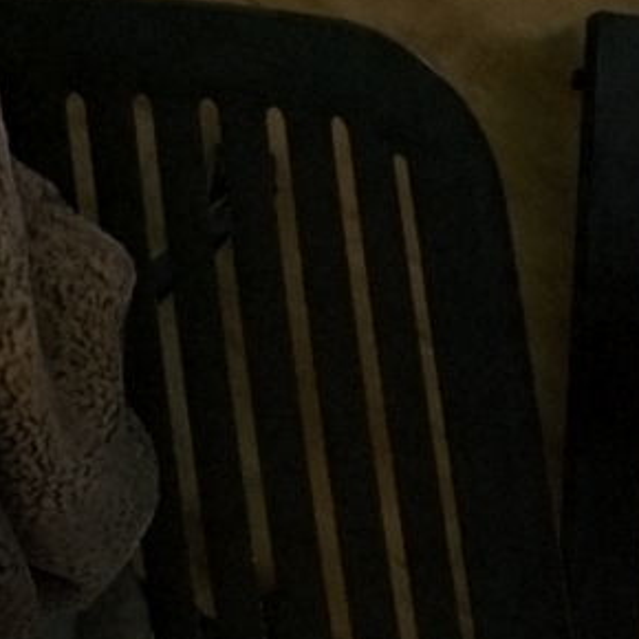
the point at (186,549) camera distance	41 cm.
the point at (419,558) depth estimate	42 cm.
the point at (166,18) to the point at (186,549) straight line	21 cm.
the point at (168,36) depth from viewpoint	37 cm.
point-to-point distance the point at (168,36)–the point at (104,576)	19 cm.
distance between the point at (120,234) and the point at (219,419)	8 cm.
camera range to the point at (219,419)	41 cm.
the point at (166,18) vs the point at (104,576) closest	The point at (104,576).
